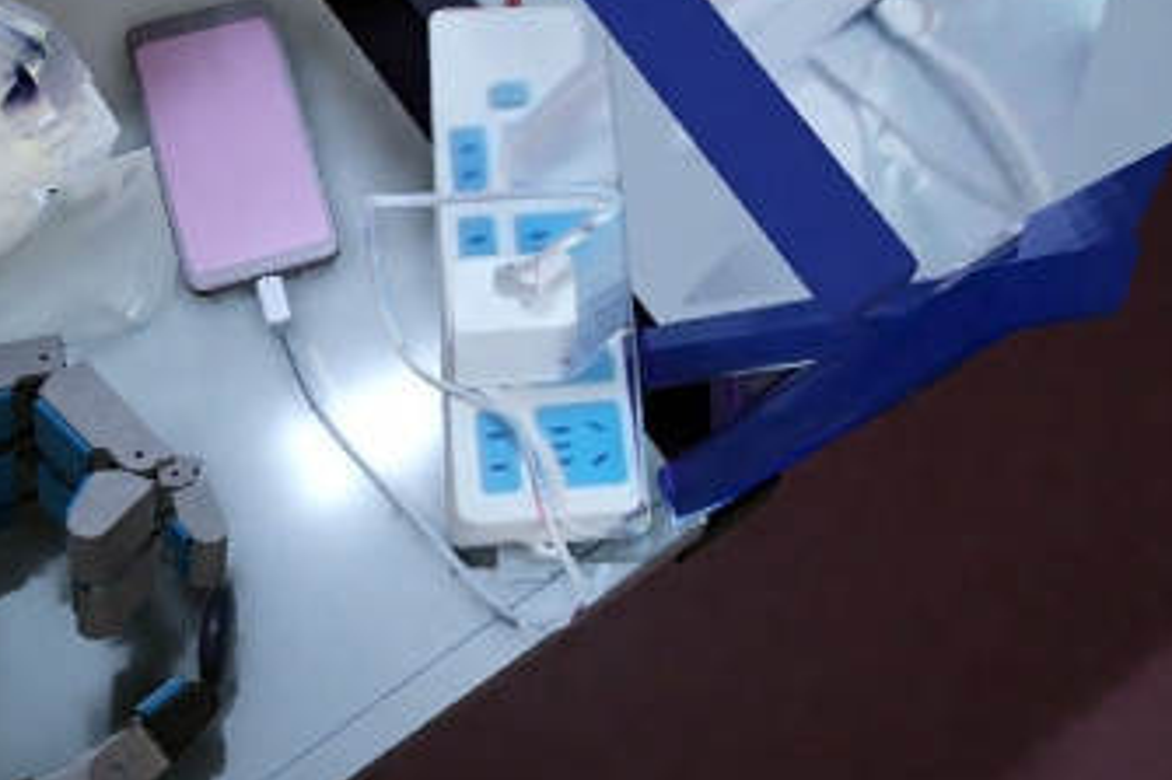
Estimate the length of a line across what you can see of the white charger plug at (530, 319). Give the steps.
True size ≈ 4.6 cm
Opposite edges: (451, 322), (577, 318)
Size in the image = √((577 − 451)² + (322 − 318)²) = 126 px
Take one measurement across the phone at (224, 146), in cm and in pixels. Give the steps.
True size ≈ 6.6 cm
Opposite edges: (154, 165), (307, 125)
Size in the image = √((307 − 154)² + (165 − 125)²) = 158 px
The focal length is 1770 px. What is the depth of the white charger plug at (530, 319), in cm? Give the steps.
Depth = focal length × true size ÷ size in the image = 1770 × 4.6 ÷ 126 = 64.6 cm
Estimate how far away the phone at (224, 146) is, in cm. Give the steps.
Depth = focal length × true size ÷ size in the image = 1770 × 6.6 ÷ 158 = 73.9 cm
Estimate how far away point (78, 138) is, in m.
0.694
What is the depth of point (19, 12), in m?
0.691
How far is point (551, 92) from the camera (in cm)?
76.2
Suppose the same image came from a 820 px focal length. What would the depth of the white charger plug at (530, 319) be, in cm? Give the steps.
Depth = focal length × true size ÷ size in the image = 820 × 4.6 ÷ 126 = 29.9 cm
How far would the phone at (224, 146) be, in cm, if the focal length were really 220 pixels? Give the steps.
Depth = focal length × true size ÷ size in the image = 220 × 6.6 ÷ 158 = 9.2 cm
